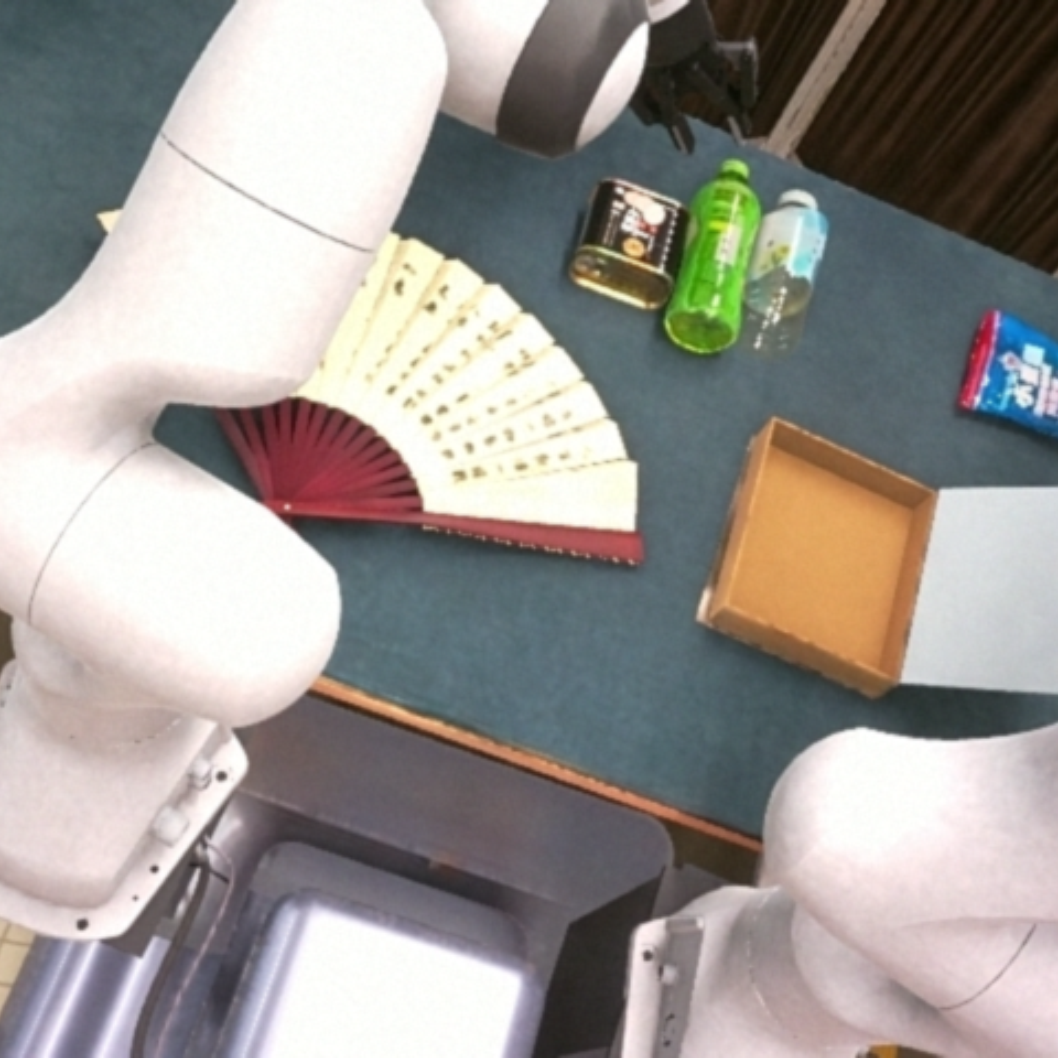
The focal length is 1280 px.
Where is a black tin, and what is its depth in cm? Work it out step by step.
Location: (618, 230)
Opposite edges: (613, 297), (648, 192)
Apparent size = sqrt((648 - 613)**2 + (297 - 192)**2) = 111 px
Physical size ~ 10.3 cm
Depth = focal length * physical size / apparent size = 1280 * 10.3 / 111 = 118.8 cm
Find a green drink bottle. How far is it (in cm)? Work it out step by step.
Location: (728, 250)
Opposite edges: (683, 253), (746, 267)
Apparent size = sqrt((746 - 683)**2 + (267 - 253)**2) = 65 px
Physical size ~ 6.0 cm
Depth = focal length * physical size / apparent size = 1280 * 6.0 / 65 = 118.2 cm
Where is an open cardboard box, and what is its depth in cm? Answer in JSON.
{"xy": [805, 605], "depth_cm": 112.3}
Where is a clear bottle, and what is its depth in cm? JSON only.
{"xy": [776, 303], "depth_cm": 118.2}
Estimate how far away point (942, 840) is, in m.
0.61
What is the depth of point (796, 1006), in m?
0.79
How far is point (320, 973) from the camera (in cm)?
87.0
